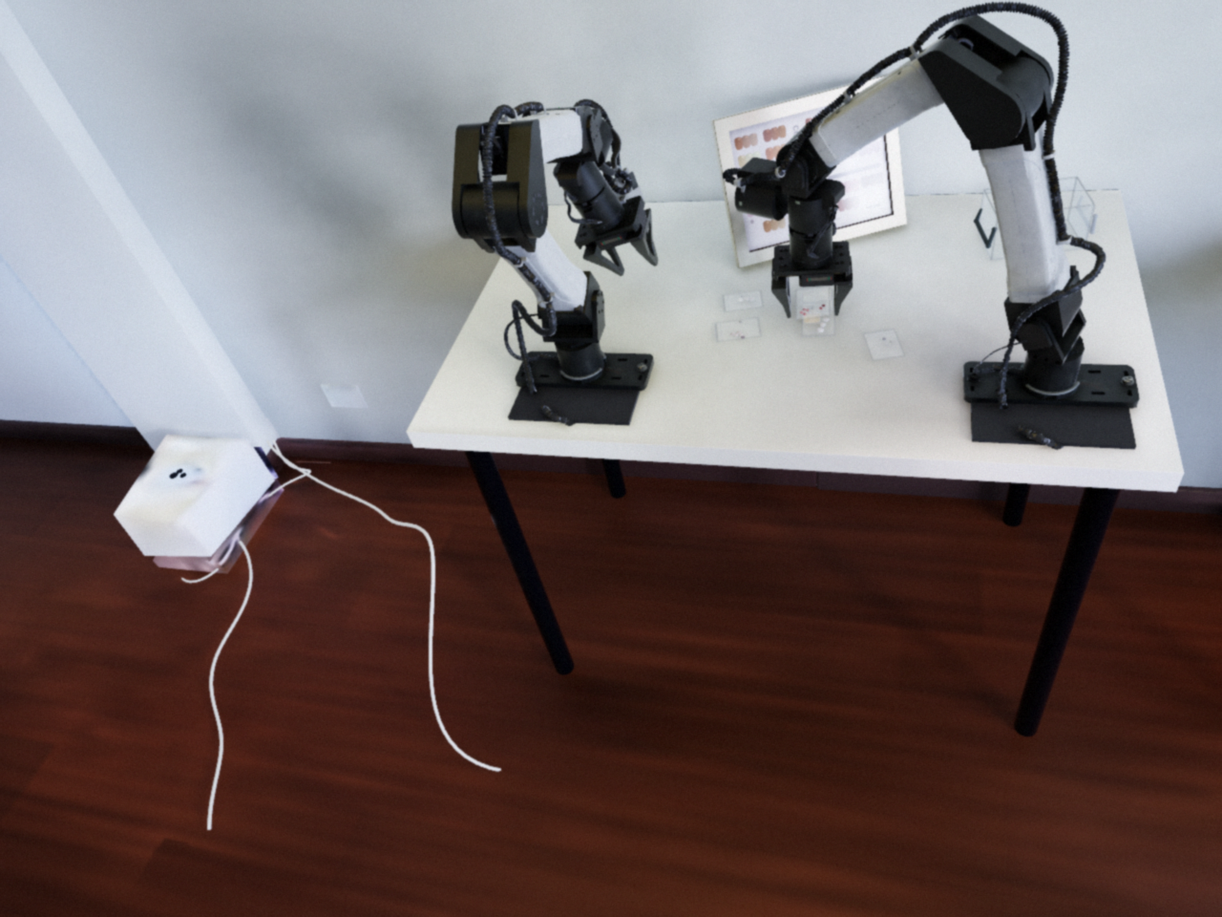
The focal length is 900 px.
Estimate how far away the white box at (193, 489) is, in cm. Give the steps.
Physical span ≈ 35.4 cm
Endpoints: (141, 552), (236, 438)
Apparent span = √((236 - 141)² + (552 - 438)²) = 148 px
Distance = focal length · physical span / apparent span = 900 · 35.4 / 148 = 215.3 cm
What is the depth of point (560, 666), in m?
1.830
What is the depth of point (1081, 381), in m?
1.130
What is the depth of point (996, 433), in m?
1.109
